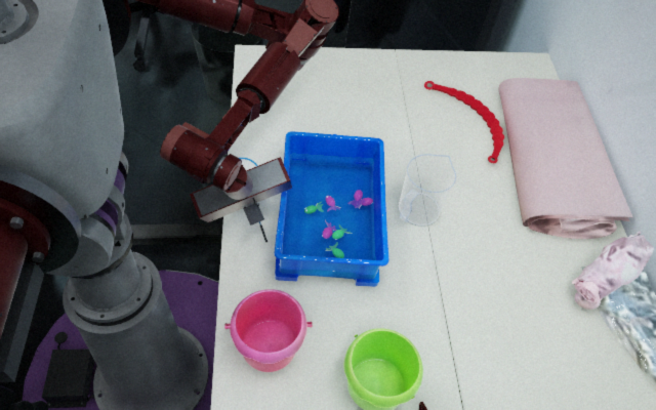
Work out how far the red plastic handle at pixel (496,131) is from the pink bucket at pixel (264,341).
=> around 71.4 centimetres
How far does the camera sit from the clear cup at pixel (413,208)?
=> around 110.3 centimetres
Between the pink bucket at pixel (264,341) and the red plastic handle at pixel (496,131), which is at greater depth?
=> the red plastic handle
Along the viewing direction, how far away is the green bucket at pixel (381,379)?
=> around 94.6 centimetres
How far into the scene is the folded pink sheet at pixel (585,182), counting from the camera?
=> around 118.0 centimetres
